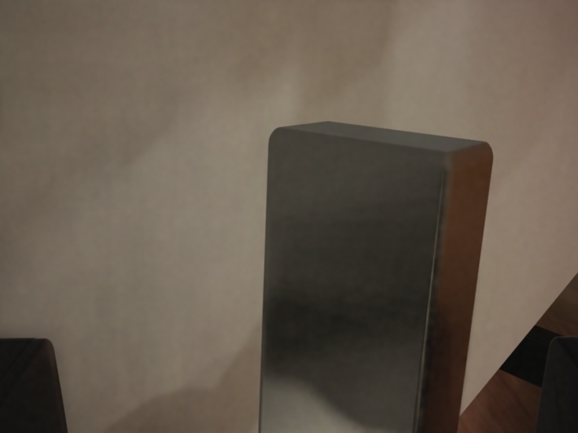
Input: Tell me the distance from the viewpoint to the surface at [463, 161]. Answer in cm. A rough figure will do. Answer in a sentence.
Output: In this image, the depth of the surface at [463, 161] is roughly 6 centimetres.
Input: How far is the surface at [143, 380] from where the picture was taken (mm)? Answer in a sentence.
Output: The surface at [143, 380] lies at roughly 122 millimetres from the camera.
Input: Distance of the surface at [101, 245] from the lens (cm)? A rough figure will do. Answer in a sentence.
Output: Relative to the camera, the surface at [101, 245] sits at a depth of 11 centimetres.
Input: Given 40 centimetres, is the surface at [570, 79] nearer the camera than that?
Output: yes
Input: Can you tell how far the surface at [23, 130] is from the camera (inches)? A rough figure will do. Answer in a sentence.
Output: From the viewpoint of this photo, the surface at [23, 130] is 4 inches away.
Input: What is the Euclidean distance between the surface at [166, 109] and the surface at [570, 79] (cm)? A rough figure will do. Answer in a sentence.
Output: Going straight from the surface at [166, 109] to the surface at [570, 79] covers 28 centimetres.
